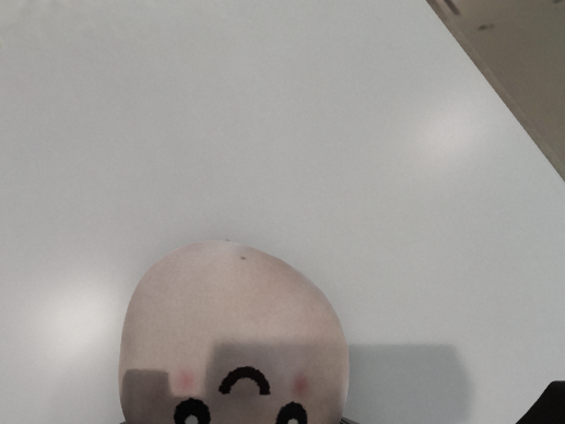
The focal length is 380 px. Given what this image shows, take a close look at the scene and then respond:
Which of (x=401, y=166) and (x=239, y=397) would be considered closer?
(x=239, y=397)

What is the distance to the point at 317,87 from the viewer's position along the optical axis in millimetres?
237

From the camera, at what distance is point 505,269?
0.220m

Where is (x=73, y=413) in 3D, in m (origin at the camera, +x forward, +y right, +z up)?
(0.157, -0.094, -0.091)

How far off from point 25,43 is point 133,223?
0.430 feet

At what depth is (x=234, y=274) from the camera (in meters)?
0.126

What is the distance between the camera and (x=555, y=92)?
1.304 m

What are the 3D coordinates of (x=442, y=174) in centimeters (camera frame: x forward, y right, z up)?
(23.3, 9.2, 2.2)

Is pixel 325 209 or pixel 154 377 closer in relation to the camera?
pixel 154 377

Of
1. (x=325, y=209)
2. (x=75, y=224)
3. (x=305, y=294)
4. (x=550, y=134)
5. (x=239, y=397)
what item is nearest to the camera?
(x=239, y=397)

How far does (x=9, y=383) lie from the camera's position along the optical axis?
0.156m

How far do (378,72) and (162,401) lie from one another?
224mm

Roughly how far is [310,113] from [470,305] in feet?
0.454

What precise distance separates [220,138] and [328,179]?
0.217ft

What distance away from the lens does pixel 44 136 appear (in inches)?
7.69

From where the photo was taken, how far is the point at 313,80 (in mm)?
238

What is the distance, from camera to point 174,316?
0.380 feet
